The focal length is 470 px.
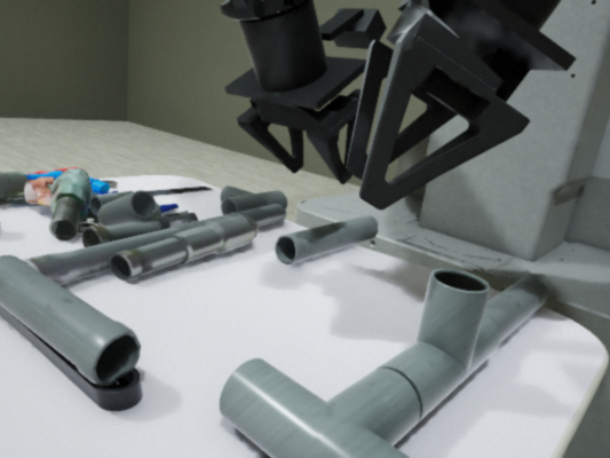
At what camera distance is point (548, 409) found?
269 mm

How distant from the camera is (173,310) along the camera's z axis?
32.1 cm

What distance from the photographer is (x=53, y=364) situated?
0.249m

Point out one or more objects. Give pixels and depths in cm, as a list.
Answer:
- grey stepped pipe [244, 228]: 43.5 cm
- grey green valve [74, 186]: 46.9 cm
- grey tee [363, 416]: 19.5 cm
- grey pipe fitting [446, 358]: 24.9 cm

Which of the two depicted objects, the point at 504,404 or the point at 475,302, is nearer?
the point at 475,302

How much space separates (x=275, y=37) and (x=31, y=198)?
0.999ft

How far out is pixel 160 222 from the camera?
1.411ft

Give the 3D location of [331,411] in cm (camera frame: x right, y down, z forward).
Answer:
(1.1, 7.5, 19.3)

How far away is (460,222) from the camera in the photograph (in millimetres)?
644

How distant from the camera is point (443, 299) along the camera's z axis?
246 mm

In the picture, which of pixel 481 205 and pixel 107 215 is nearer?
pixel 107 215

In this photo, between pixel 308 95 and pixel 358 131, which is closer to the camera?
pixel 358 131

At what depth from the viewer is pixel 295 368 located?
27.5 centimetres

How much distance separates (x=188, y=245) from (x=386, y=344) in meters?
0.178

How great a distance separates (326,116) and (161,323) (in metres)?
0.187

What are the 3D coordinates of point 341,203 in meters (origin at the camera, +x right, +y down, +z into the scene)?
(0.058, -0.041, 0.752)

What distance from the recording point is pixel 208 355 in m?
0.276

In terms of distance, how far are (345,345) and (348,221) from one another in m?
0.207
